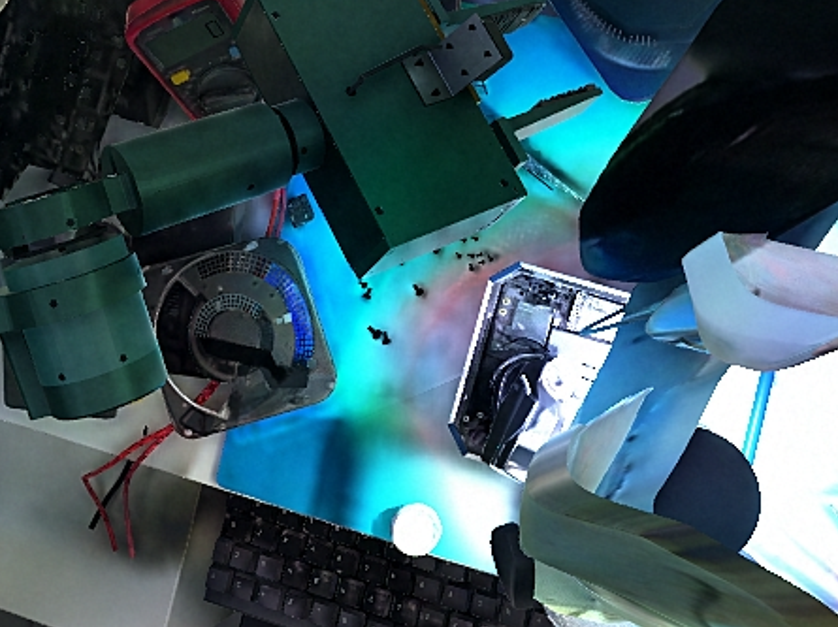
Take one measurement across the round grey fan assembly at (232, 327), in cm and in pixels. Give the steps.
Real size ≈ 11.8 cm
Opposite edges: (210, 250), (260, 419)
Apparent size = √((260 - 210)² + (419 - 250)²) = 176 px
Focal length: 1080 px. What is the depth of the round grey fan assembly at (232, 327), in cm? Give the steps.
Depth = focal length × real size / apparent size = 1080 × 11.8 / 176 = 72.4 cm
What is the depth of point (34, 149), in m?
0.739
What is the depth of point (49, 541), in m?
0.852
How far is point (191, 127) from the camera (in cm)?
49.4
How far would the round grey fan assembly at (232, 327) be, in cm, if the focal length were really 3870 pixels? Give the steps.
Depth = focal length × real size / apparent size = 3870 × 11.8 / 176 = 259.5 cm
